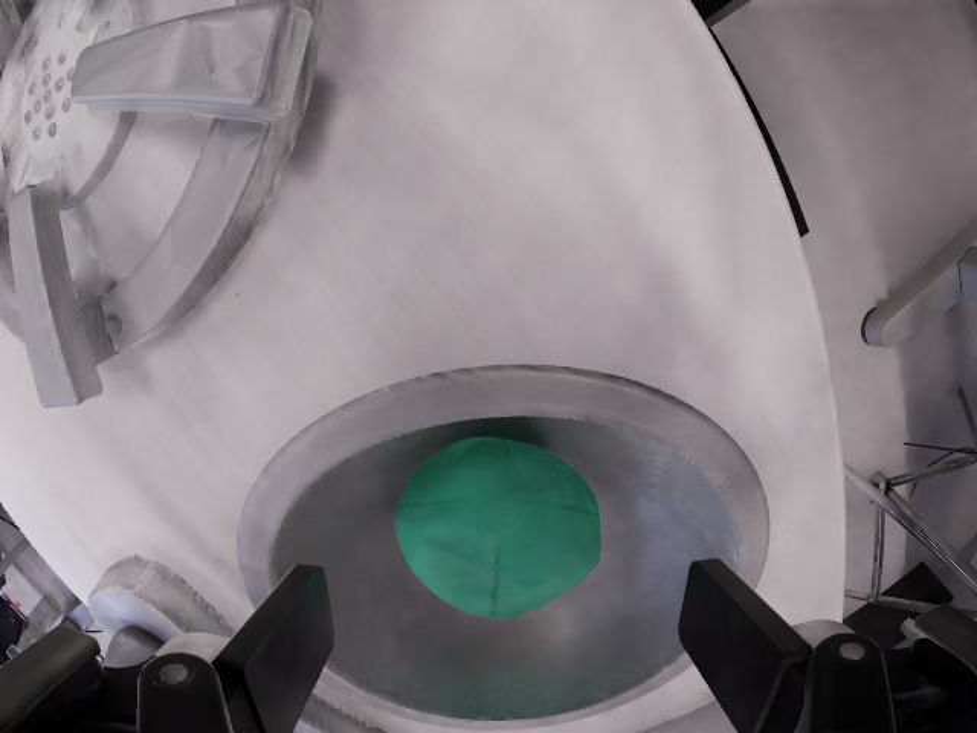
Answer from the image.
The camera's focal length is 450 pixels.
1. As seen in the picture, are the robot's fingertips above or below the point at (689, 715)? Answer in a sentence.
In the picture, the robot's fingertips are above the point at (689, 715).
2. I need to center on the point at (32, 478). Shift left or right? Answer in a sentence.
I'd say left.
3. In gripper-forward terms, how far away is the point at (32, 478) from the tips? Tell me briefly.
About 0.011 metres along the axis.
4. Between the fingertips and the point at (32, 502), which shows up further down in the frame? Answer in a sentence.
The fingertips are further down in the frame.
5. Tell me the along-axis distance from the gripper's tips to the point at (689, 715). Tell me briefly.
Close to 0.052 metres.
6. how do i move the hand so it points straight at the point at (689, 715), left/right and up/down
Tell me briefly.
About 0.089 metres to the right and 0.114 metres down.
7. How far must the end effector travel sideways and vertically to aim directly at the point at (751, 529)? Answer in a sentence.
That's 0.070 metres to the right and 0.005 metres up.
